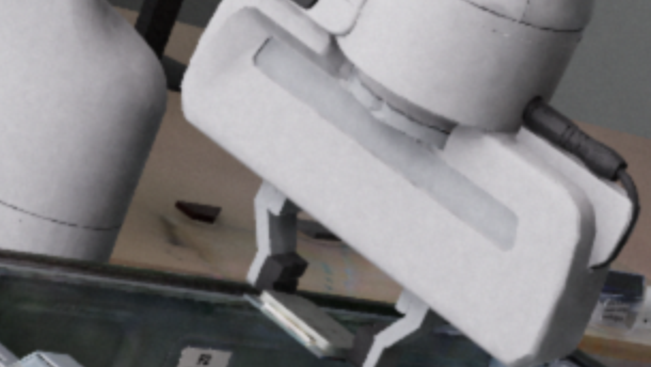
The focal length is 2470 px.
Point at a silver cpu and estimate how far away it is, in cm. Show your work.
Pixel: (306, 316)
Edges: (265, 290), (345, 353)
Size in pixels = sqrt((345 - 265)^2 + (353 - 290)^2) = 102 px
Physical size: about 4.3 cm
Distance = focal length * physical size / size in pixels = 2470 * 4.3 / 102 = 104.1 cm
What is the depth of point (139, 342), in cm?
119.2
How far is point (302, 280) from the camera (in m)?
2.365
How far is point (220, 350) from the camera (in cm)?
122.8
